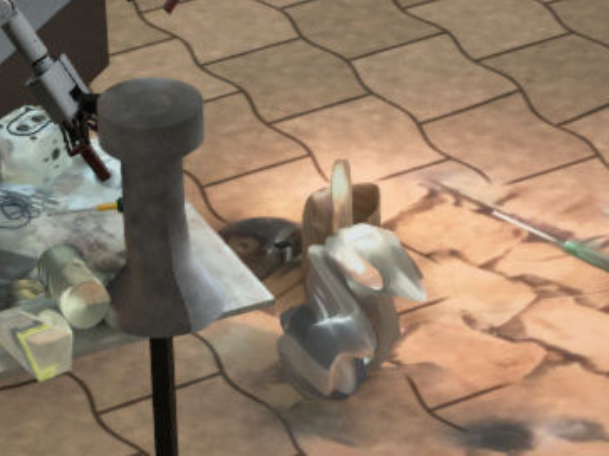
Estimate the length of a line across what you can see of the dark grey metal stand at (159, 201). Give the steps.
Actual span ~ 38.0 cm
Edges: (155, 77), (165, 336)
Span in the image = sqrt((165 - 155)**2 + (336 - 77)**2) = 259 px
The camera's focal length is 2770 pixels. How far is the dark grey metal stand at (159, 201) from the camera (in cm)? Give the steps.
Depth = focal length * actual span / span in the image = 2770 * 38.0 / 259 = 406.4 cm
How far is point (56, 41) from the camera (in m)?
4.86
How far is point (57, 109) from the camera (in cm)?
436.4
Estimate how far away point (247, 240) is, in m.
4.88
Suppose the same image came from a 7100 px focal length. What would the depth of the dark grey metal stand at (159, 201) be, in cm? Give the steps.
Depth = focal length * actual span / span in the image = 7100 * 38.0 / 259 = 1041.7 cm
